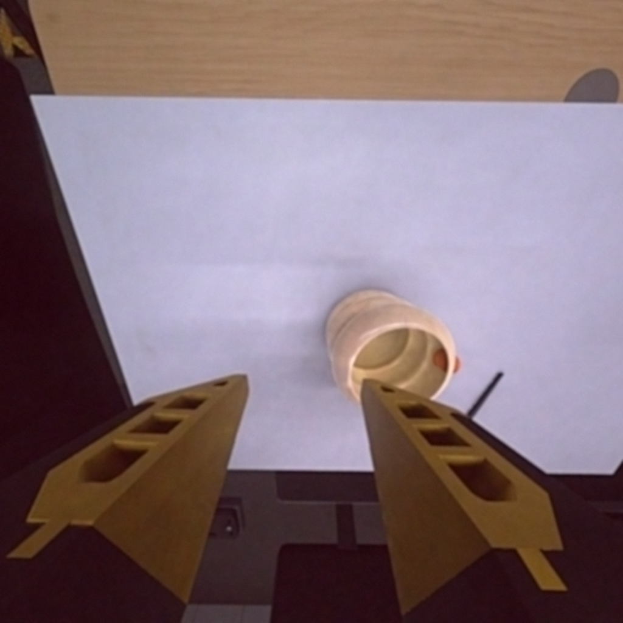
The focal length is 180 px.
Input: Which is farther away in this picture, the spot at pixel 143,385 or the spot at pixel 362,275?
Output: The farther one is the spot at pixel 143,385.
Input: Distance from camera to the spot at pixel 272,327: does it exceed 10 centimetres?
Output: yes
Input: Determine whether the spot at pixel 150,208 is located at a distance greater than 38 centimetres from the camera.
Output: no
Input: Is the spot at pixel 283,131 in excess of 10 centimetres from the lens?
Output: yes
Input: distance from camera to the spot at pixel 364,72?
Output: Approximately 17.9 centimetres.
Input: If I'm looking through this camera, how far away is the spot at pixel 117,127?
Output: Close to 17.7 centimetres.
